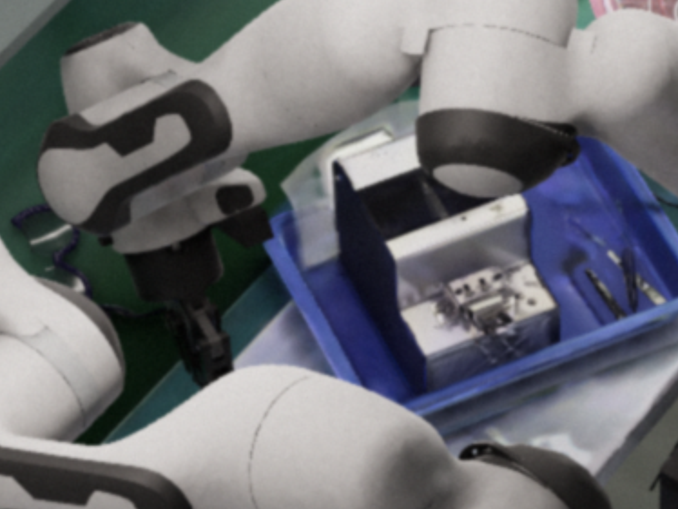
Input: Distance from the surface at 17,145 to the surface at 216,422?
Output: 1.1 m
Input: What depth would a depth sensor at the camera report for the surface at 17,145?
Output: 4.4 m
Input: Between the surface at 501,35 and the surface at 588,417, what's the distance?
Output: 0.6 m
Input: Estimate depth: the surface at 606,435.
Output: 4.2 m
